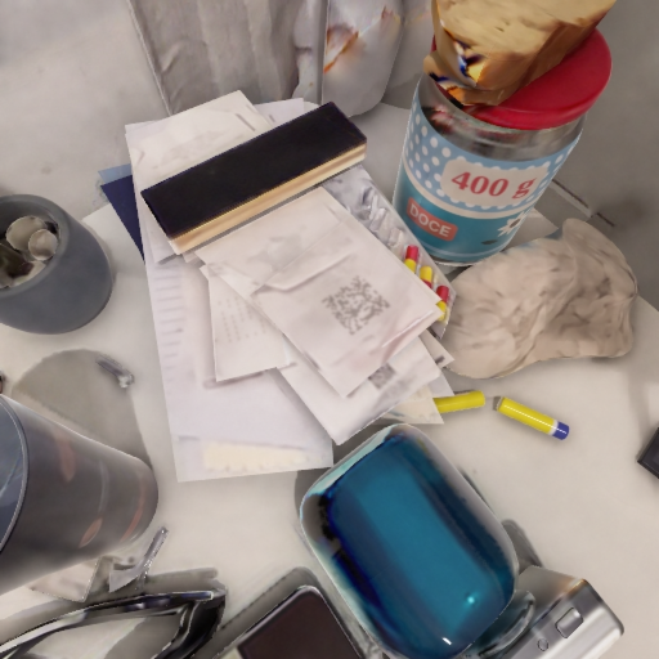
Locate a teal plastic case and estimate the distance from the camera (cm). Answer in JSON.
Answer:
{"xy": [435, 555], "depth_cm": 19.8}

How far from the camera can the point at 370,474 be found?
0.212m

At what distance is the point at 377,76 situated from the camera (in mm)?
341

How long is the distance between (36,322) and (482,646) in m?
0.301

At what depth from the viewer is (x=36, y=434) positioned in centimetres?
14.8

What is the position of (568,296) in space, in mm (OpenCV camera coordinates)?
(156, -21, 282)

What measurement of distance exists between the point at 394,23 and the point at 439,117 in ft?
0.438

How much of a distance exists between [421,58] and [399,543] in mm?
344

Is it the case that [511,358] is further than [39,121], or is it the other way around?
[39,121]

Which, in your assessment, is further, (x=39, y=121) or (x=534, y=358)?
(x=39, y=121)

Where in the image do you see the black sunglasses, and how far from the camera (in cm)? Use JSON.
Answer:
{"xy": [206, 621], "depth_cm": 23.5}

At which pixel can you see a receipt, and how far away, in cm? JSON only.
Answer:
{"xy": [357, 327], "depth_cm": 23.6}

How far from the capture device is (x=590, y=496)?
0.861 ft

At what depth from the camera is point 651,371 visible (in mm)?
292

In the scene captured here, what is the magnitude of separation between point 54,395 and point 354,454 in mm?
206

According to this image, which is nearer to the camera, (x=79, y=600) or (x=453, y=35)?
(x=453, y=35)

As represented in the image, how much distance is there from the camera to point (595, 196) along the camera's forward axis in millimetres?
929

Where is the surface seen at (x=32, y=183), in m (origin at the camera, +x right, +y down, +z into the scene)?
(-0.230, -0.113, 0.335)

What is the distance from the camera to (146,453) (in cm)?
27.4

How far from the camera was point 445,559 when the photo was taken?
0.197 m
